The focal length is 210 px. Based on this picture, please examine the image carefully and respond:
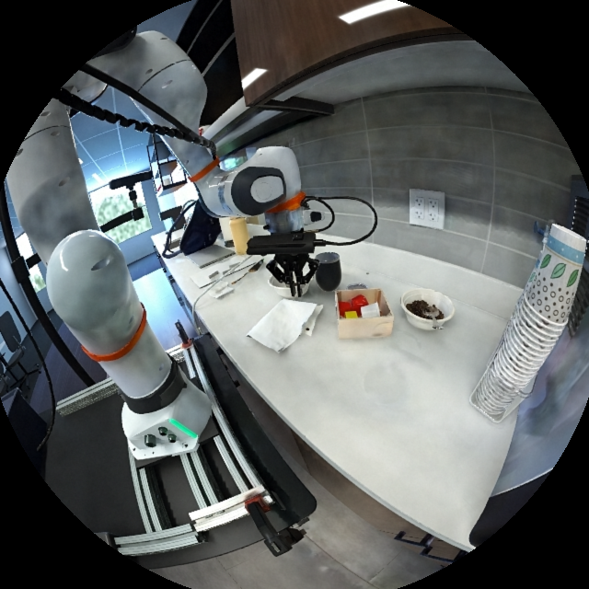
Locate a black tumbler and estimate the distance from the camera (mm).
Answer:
(332, 267), 643 mm

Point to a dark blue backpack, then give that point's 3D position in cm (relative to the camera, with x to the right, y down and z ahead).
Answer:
[195, 240], at (-66.8, -36.3, 131.6)

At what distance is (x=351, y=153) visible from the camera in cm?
62.5

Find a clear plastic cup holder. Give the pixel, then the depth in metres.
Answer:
(504, 398), 0.201 metres

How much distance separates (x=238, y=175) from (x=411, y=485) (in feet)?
1.82

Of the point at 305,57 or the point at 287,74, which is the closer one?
the point at 305,57

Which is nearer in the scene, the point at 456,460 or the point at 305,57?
the point at 456,460

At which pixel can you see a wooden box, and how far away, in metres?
(381, 329), 0.473 metres

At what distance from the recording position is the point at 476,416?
25.0 cm

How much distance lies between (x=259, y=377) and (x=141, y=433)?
0.900 feet

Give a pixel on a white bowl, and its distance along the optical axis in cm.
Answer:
[416, 320], 46.1 cm

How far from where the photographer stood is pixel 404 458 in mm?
238

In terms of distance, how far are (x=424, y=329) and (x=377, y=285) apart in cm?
25.8

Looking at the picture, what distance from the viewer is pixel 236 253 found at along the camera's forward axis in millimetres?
1209

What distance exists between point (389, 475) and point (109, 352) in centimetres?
42.7

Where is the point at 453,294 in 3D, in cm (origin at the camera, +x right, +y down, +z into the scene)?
(50.2, -0.1, 55.1)

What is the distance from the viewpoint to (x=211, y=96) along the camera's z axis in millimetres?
708

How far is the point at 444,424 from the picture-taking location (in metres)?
0.27

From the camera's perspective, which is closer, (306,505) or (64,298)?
(64,298)

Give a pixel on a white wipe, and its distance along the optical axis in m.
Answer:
[269,329], 0.546 m

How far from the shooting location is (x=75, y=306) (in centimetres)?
11.6

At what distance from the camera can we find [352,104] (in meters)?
0.51

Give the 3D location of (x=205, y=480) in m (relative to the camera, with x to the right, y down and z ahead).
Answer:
(-0.150, 0.314, 0.244)
